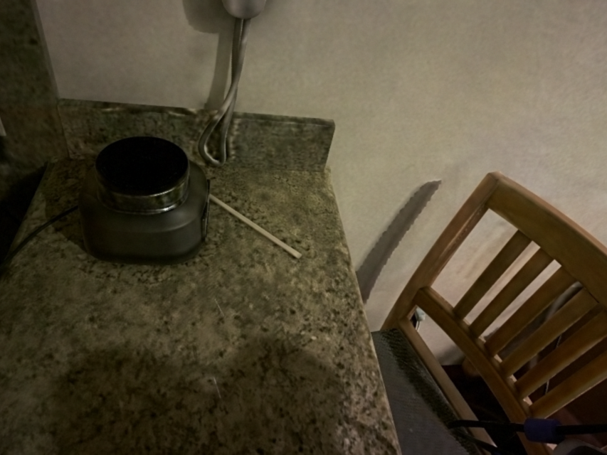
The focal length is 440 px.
For this image, determine the depth of the wooden chair seen at (422, 395).
90.7 centimetres
What's the distance between the surface at (257, 20) and the wooden chair seen at (422, 395)?
77.2 centimetres
Please verify whether the lens is less than 200 centimetres from the thin stick seen at (277, 242).
yes
Which of these two is further from the camera: the surface at (566, 77), the surface at (77, 372)?
the surface at (566, 77)
what depth is the surface at (325, 51) at
69.6 centimetres
Between the surface at (341, 84) and the surface at (24, 28), which is at greater depth?
the surface at (341, 84)
Length of the straight line joining the surface at (341, 84) and the thin stick seen at (277, 242)?
29.1 centimetres
